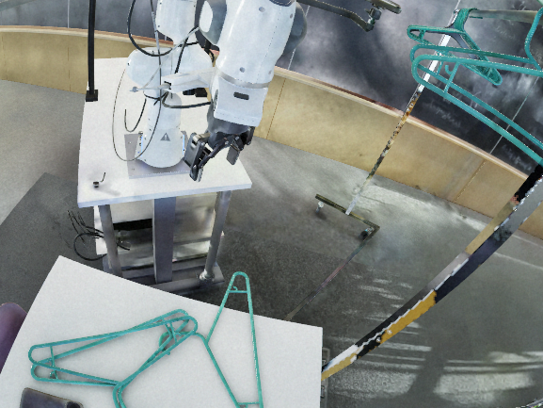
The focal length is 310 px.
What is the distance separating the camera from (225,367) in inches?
25.16

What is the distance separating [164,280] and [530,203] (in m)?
1.47

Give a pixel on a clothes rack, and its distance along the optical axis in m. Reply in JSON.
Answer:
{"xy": [489, 243], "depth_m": 0.321}

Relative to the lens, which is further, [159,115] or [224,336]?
[159,115]

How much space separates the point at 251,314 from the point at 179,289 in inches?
32.16

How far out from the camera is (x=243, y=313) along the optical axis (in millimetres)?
754

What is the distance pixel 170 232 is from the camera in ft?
3.89

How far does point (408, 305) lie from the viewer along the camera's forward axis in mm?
454

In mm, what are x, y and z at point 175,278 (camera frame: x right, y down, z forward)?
(-490, 380, 1499)

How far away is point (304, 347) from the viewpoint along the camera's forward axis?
0.73 meters

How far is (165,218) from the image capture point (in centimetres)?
111.3

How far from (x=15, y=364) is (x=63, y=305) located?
0.657 ft

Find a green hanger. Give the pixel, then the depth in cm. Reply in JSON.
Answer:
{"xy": [103, 335], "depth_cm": 57.6}

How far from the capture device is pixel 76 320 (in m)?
0.60

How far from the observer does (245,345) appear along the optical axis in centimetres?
69.3

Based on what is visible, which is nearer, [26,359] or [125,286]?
[26,359]

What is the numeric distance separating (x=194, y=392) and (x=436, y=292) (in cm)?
53.0

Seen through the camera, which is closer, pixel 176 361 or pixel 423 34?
pixel 176 361

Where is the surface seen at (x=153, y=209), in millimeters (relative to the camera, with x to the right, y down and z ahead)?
(-428, 21, 1071)
